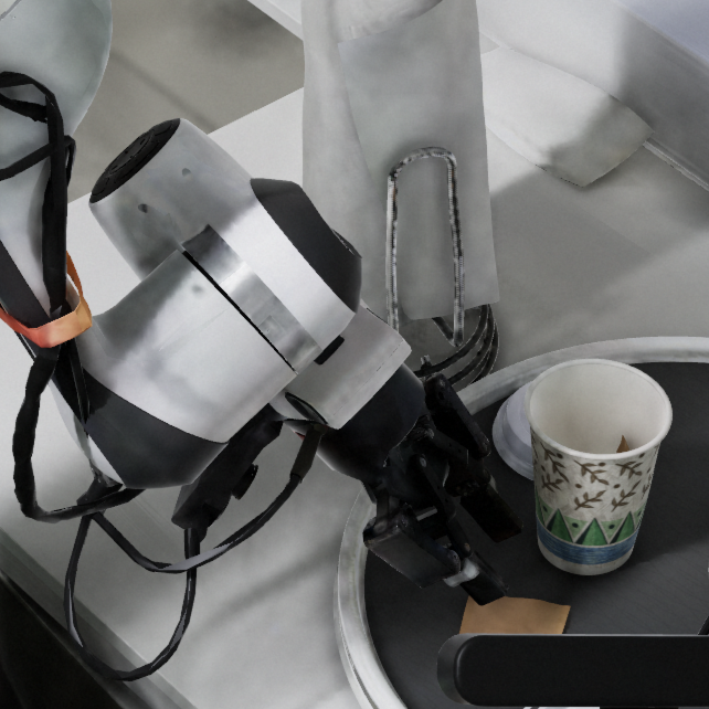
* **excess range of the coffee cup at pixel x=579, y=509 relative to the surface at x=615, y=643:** 0.66 metres.
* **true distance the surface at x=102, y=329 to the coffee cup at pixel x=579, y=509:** 0.38 metres.
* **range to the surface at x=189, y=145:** 2.04 metres.
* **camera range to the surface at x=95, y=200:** 2.05 metres.
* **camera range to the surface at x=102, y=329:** 1.98 metres.
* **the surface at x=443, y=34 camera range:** 2.24 metres.
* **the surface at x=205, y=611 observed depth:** 2.27 metres.
